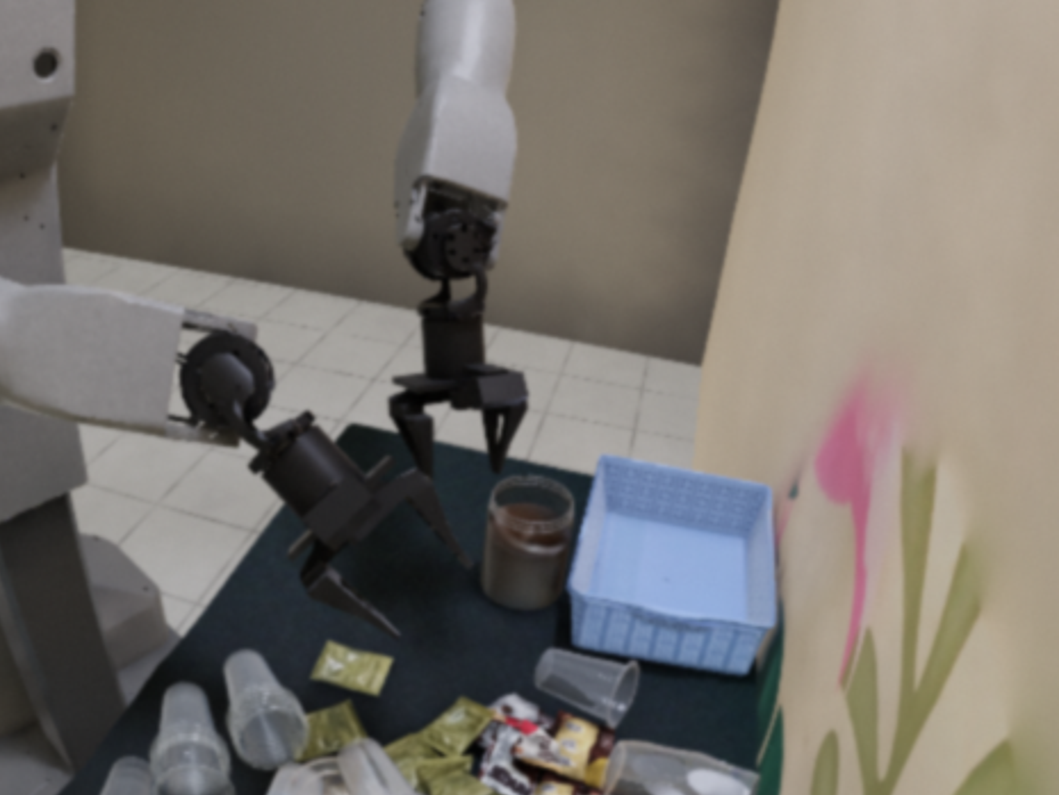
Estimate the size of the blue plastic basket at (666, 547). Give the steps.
Actual span ≈ 21.4 cm
Edge pixels: (576, 547), (773, 585)
Span in pixels = √((773 − 576)² + (585 − 547)²) = 201 px
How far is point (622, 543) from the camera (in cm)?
100.1
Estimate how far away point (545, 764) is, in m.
0.647
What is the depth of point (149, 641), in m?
1.284
